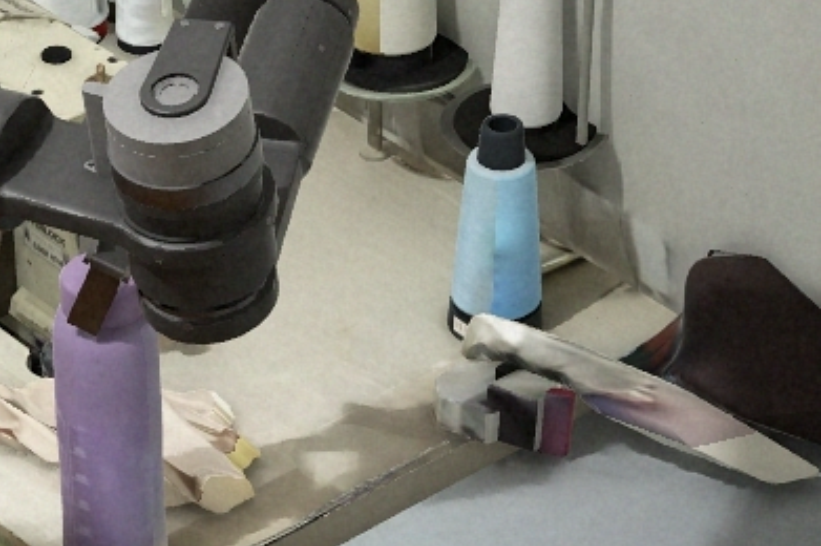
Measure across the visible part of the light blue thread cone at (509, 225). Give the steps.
True size ~ 5.9 cm
Endpoints: (458, 227), (539, 224)
Size in the image = sqrt((539 - 458)**2 + (227 - 224)**2) = 81 px
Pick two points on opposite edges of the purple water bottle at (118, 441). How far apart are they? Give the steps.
True size ~ 7.1 cm
Endpoints: (57, 444), (163, 440)
Size in the image = sqrt((163 - 57)**2 + (444 - 440)**2) = 106 px
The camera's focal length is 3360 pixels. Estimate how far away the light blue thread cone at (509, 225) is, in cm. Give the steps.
Distance = focal length * true size / size in the image = 3360 * 5.9 / 81 = 244.7 cm
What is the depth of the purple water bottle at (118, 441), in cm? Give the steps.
Distance = focal length * true size / size in the image = 3360 * 7.1 / 106 = 225.1 cm
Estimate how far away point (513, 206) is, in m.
2.44
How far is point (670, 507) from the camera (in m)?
2.36
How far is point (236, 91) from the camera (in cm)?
167.3
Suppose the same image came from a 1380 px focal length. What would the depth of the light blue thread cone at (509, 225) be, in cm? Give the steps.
Distance = focal length * true size / size in the image = 1380 * 5.9 / 81 = 100.5 cm
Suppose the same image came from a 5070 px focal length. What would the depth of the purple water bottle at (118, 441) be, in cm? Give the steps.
Distance = focal length * true size / size in the image = 5070 * 7.1 / 106 = 339.6 cm
